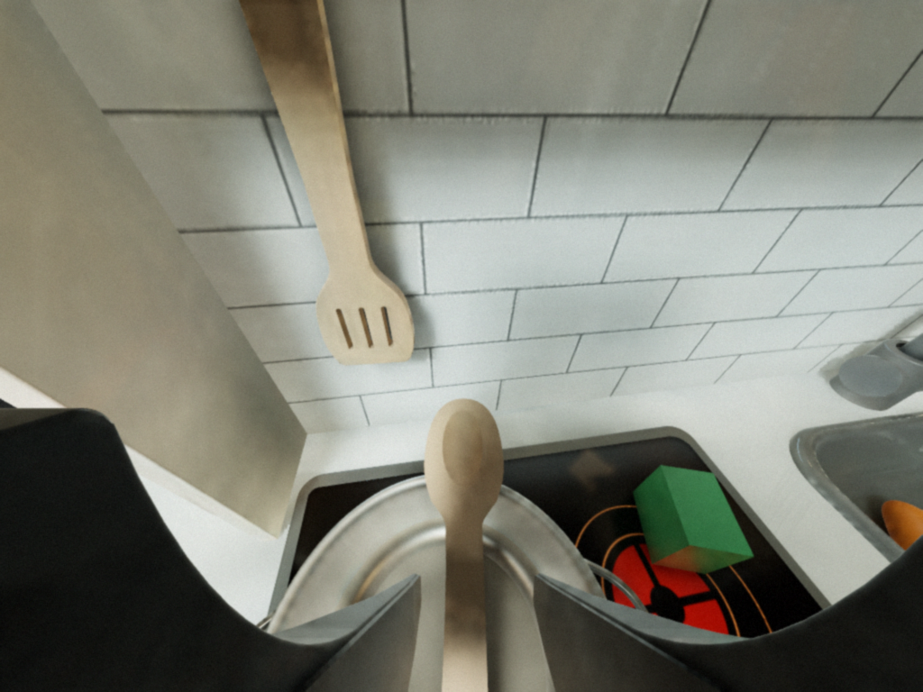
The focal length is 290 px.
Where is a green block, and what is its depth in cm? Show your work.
Location: (677, 508)
Endpoints: (643, 533), (728, 503)
Apparent size = sqrt((728 - 643)^2 + (533 - 503)^2) = 90 px
Real size: about 4.5 cm
Distance = focal length * real size / apparent size = 290 * 4.5 / 90 = 14.5 cm
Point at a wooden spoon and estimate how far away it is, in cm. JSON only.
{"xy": [468, 423], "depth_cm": 13.8}
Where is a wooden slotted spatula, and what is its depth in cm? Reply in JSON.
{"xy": [282, 23], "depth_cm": 6.9}
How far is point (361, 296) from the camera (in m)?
0.121
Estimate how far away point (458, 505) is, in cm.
12.3
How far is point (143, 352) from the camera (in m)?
0.096
